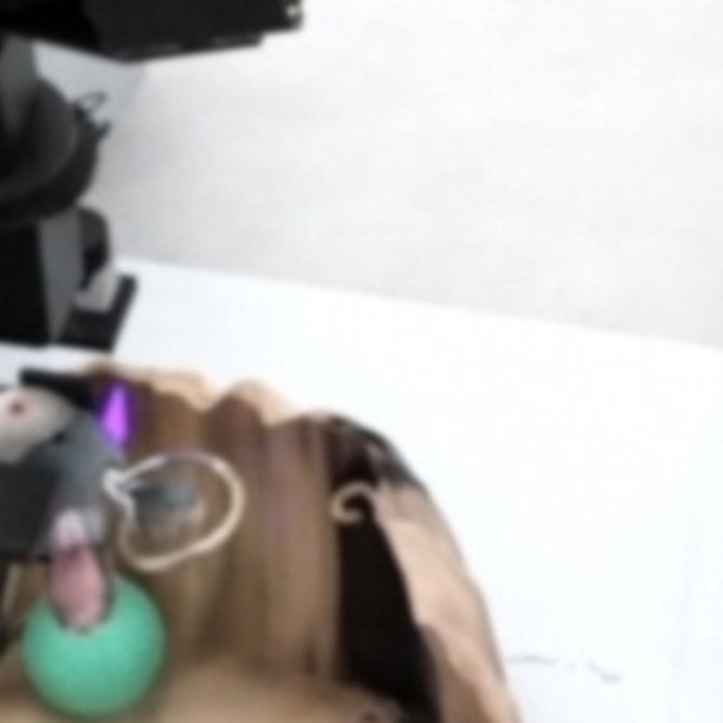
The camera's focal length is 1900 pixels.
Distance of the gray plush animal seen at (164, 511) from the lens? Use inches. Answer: 18.9
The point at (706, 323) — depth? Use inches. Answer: 31.0
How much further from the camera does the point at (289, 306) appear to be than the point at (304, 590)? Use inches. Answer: 7.1
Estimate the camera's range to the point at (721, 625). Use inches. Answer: 25.5
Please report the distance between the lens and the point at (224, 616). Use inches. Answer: 24.8
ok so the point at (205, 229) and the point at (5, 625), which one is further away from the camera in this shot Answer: point at (205, 229)
